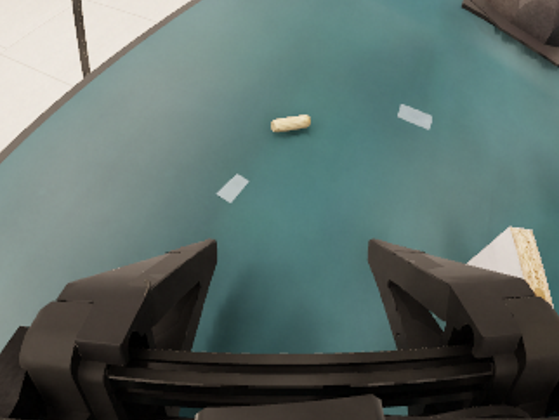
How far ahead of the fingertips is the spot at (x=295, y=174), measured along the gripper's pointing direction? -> 8 centimeters
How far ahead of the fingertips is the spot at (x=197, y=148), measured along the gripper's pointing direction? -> 8 centimeters
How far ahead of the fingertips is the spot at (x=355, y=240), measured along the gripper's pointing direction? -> 4 centimeters
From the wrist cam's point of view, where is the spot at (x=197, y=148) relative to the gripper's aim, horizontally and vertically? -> 5 centimeters left and 1 centimeter up
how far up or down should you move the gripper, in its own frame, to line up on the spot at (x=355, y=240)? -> 3 centimeters down
